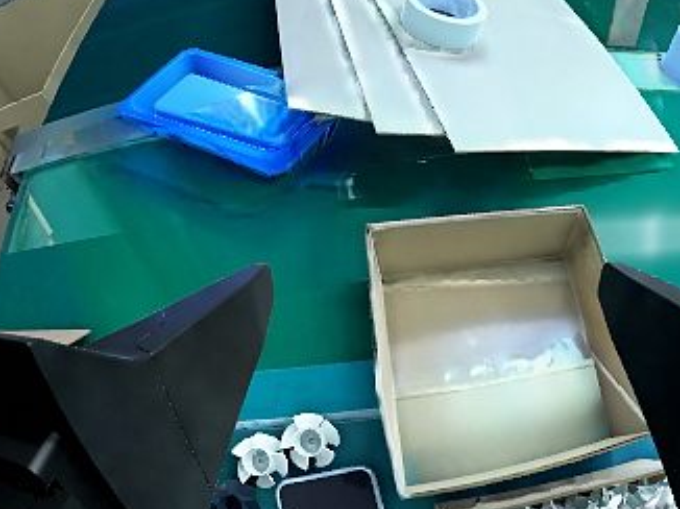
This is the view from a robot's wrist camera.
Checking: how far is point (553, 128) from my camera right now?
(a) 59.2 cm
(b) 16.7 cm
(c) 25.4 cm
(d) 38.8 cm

(d)

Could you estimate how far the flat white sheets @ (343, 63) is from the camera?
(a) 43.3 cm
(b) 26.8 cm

(a)

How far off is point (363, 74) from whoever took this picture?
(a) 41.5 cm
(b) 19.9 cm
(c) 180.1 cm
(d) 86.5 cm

(a)

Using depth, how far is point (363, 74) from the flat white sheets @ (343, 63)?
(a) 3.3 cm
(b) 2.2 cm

(a)

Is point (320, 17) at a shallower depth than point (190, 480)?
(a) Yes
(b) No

(b)

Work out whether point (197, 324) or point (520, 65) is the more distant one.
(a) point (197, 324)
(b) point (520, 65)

(b)

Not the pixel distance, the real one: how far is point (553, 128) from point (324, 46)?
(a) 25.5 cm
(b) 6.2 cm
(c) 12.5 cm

(a)

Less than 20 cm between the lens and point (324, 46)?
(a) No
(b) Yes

(a)

